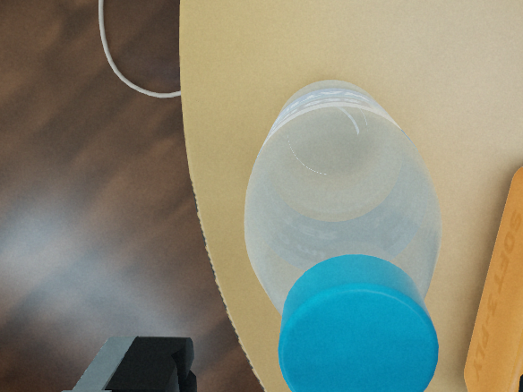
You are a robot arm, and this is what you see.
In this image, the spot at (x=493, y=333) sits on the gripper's right.
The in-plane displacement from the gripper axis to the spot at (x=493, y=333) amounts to 3.9 inches right and 4.4 inches down.
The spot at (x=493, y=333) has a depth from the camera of 12.1 inches.
